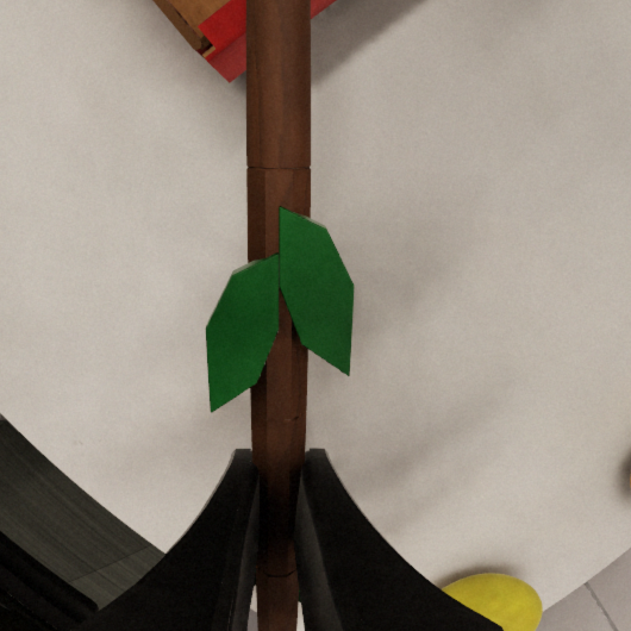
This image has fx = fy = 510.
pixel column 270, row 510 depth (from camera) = 4 inches
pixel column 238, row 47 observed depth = 4 inches
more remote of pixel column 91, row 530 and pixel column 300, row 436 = pixel column 91, row 530
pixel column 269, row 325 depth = 3 inches
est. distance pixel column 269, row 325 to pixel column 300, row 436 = 1 inch
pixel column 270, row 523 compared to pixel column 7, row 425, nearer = pixel column 270, row 523
